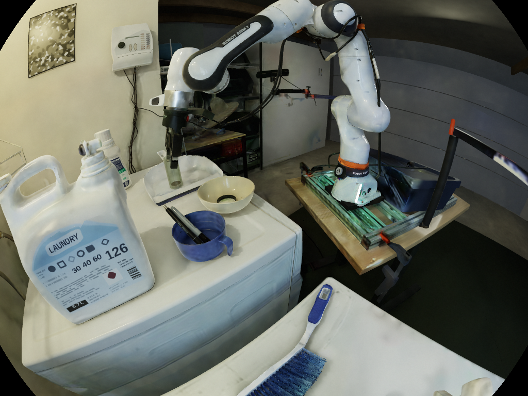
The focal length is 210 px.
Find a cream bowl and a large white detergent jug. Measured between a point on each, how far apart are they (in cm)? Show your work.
Cream bowl: pixel (213, 187), depth: about 55.5 cm
Large white detergent jug: pixel (56, 231), depth: about 17.4 cm
Gap in the image plane: about 15.4 cm
Depth gap = 55.5 - 17.4 = 38.1 cm
Straight-line distance = sqrt(gap in the image plane^2 + depth gap^2) = sqrt(15.4^2 + 38.1^2) = 41.1 cm
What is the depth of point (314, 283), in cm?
145.2
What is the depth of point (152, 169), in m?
0.650
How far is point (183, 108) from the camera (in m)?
0.511
